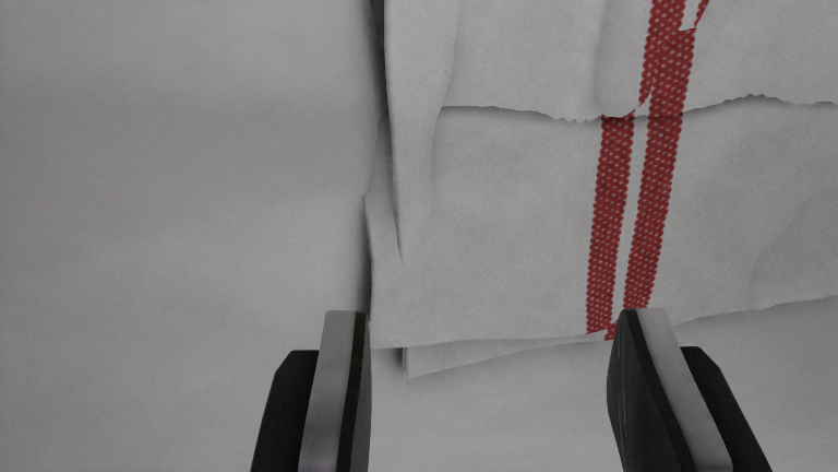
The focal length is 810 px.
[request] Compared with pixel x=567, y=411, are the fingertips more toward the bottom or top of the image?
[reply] top
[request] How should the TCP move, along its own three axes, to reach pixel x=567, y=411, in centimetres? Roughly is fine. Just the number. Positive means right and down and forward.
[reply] [+4, +11, +10]
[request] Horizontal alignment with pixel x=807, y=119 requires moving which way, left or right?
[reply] right
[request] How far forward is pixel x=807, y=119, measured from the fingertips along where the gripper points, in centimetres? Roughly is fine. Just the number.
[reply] 11
